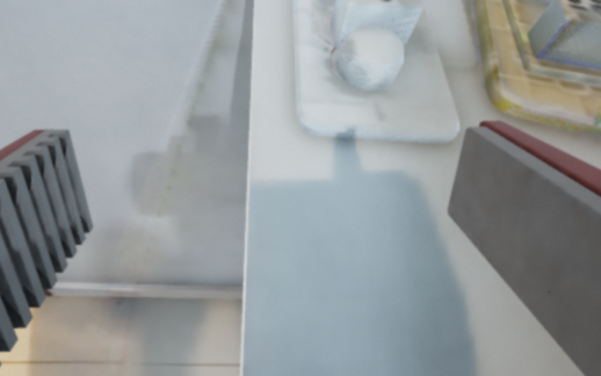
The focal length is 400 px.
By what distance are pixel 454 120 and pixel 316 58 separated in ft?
0.194

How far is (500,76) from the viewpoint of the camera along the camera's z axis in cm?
17.3

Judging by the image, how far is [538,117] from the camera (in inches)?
6.72

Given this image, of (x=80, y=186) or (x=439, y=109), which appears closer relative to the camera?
(x=80, y=186)

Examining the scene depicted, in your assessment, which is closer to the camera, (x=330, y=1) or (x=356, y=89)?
(x=356, y=89)

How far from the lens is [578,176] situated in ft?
0.177

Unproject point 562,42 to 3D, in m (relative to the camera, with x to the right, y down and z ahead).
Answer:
(0.103, -0.058, 0.169)

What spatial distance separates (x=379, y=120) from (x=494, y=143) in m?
0.088

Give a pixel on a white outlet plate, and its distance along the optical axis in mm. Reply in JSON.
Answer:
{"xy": [386, 56], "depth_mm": 151}

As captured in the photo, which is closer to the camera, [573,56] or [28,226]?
[28,226]

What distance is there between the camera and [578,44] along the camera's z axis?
17.0 centimetres

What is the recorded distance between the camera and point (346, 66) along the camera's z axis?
156mm

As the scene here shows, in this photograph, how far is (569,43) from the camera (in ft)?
0.556

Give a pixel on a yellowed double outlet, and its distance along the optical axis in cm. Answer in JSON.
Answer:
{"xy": [538, 27], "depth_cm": 17.7}

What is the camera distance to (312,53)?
16.6 cm

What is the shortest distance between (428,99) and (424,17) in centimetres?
5.2

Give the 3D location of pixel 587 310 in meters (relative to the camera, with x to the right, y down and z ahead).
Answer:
(0.032, 0.014, 0.048)

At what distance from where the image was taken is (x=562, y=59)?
0.578 feet

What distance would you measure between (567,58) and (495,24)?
0.111 ft
